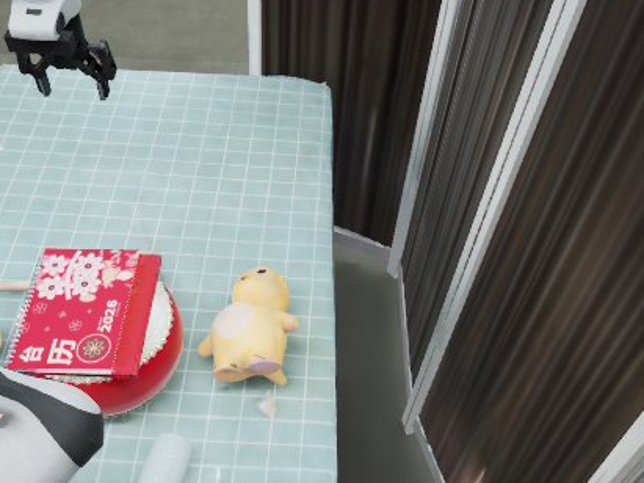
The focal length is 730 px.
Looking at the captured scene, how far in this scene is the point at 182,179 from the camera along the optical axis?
4.766 ft

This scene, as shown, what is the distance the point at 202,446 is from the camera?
1.096 m

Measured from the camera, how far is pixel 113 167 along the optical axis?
57.77 inches

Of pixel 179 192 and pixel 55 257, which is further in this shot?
pixel 179 192

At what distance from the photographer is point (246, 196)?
143.0cm

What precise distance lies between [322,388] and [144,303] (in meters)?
0.308

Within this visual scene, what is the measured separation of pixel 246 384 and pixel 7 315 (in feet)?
1.378

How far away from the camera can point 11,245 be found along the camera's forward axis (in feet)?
4.361

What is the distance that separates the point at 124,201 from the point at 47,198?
14.1 cm

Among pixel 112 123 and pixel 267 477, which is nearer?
pixel 267 477

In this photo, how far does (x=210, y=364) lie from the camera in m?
1.188

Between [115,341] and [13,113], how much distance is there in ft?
2.421

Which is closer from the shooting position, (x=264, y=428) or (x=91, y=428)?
(x=91, y=428)

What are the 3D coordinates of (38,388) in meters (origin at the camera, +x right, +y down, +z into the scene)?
(-0.285, 0.147, 0.740)

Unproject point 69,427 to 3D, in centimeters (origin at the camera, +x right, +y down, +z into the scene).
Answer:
(-25.2, 18.5, 73.1)

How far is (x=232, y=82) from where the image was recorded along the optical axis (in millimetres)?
1645

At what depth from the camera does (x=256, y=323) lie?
3.649ft
